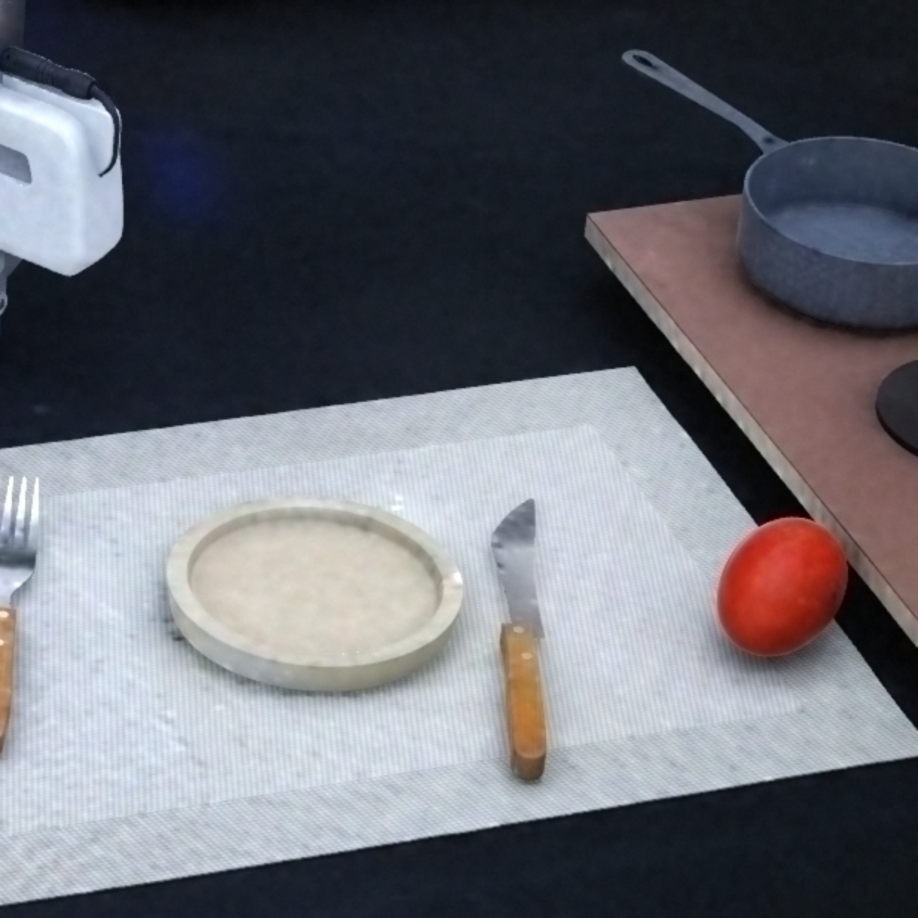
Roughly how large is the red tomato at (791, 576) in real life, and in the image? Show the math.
Physical size ≈ 6.4 cm
Edge pixels: (729, 639), (833, 535)
Size in the image = √((833 − 729)² + (639 − 535)²) = 147 px
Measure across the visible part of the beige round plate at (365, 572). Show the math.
Physical size ≈ 12.7 cm
Edge pixels: (168, 593), (462, 593)
Size in the image = 462 − 168 = 294 px
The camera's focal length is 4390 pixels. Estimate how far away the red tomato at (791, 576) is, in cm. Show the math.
Distance from the camera = focal length × physical size / size in the image = 4390 × 6.4 / 147 = 191.1 cm
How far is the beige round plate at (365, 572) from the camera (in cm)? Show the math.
Distance from the camera = focal length × physical size / size in the image = 4390 × 12.7 / 294 = 189.6 cm
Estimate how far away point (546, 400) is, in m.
2.056
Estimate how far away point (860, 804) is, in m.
1.812
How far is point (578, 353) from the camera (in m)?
2.097
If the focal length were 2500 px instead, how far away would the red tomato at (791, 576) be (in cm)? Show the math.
Distance from the camera = focal length × physical size / size in the image = 2500 × 6.4 / 147 = 108.8 cm
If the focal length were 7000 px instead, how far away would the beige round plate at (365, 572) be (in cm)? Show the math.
Distance from the camera = focal length × physical size / size in the image = 7000 × 12.7 / 294 = 302.4 cm
